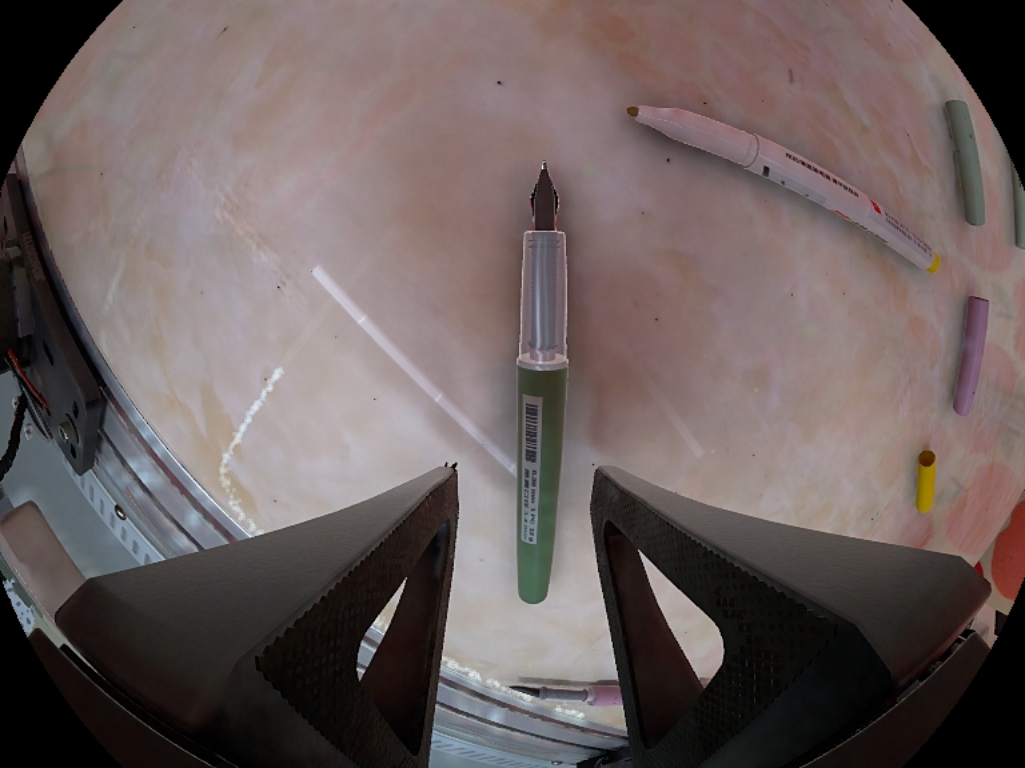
Find the true width of the dark green pen @ column 537, row 512. (in metres) Tell me briefly.
About 0.011 meters across.
The yellow pen cap @ column 921, row 488 — depth (metres)? Tell me briefly.
It's roughly 0.104 meters from the lens.
Tell which is farther away: the pink pen @ column 559, row 691 or the white pen @ column 778, row 159. Tell me briefly.
The pink pen is more distant.
distance camera the dark green pen @ column 537, row 512
(in metres) Tell me briefly.
About 0.093 meters.
